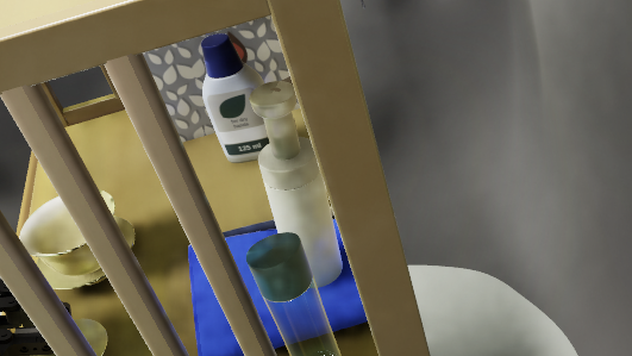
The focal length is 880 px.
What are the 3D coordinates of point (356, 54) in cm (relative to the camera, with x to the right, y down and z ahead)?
(7.7, -23.3, 165.8)

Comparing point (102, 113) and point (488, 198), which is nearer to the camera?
point (102, 113)

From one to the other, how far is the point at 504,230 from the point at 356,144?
127.6cm

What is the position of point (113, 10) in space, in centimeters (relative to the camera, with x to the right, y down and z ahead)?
(-8.6, -7.1, 38.0)

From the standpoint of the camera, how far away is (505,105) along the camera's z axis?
170.7 centimetres

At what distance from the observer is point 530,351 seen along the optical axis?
4.848 ft

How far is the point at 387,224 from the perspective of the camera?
1.568 ft

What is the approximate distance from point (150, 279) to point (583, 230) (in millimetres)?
926

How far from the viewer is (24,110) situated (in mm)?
403

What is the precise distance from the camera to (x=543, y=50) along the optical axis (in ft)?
5.012

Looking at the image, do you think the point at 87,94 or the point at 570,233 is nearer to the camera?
the point at 570,233

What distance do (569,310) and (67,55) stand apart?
1268mm

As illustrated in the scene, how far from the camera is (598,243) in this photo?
57.43 inches

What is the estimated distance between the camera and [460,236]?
1699 mm

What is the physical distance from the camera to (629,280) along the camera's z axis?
1.368 metres

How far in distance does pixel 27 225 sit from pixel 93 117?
264mm

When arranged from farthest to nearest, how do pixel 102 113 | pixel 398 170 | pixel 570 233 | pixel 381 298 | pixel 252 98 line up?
pixel 398 170
pixel 570 233
pixel 102 113
pixel 252 98
pixel 381 298
